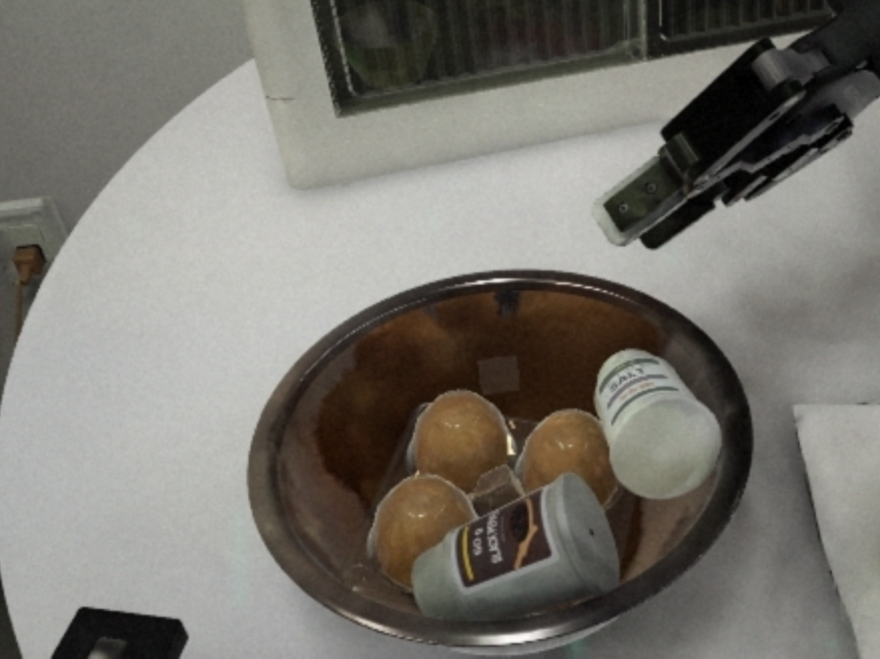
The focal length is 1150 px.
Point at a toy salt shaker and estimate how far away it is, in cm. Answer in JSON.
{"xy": [670, 427], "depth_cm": 44.3}
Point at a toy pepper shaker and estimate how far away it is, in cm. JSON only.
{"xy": [474, 567], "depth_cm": 40.1}
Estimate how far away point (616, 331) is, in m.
0.52
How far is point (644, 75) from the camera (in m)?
0.73
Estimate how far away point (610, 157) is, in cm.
73.1
